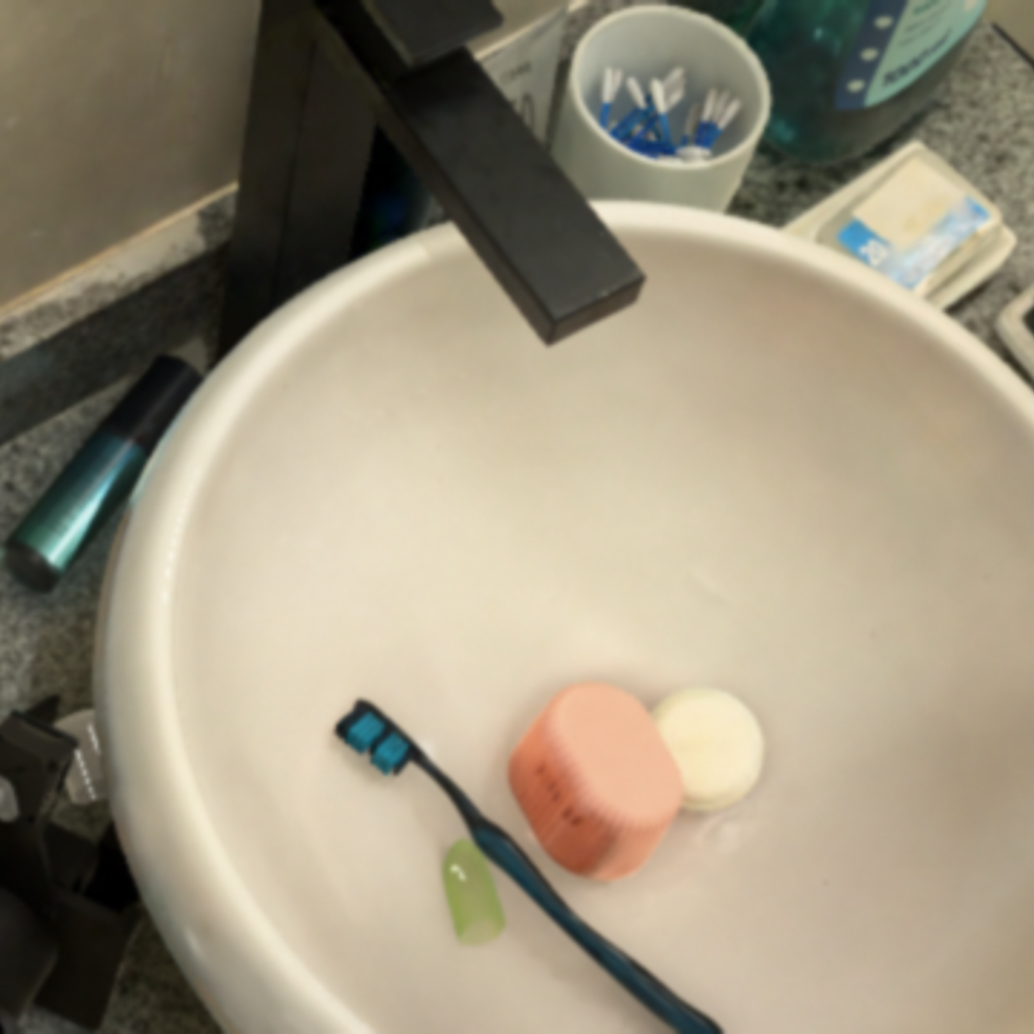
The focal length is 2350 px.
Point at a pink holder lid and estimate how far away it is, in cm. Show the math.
Pixel: (604, 822)
Edges: (550, 701), (643, 865)
Span in pixels = √((643 − 550)² + (865 − 701)²) = 189 px
Real span ≈ 6.9 cm
Depth = focal length × real span / span in pixels = 2350 × 6.9 / 189 = 85.8 cm
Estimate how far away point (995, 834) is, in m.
0.857
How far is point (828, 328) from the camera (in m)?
0.887
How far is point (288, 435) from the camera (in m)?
0.857
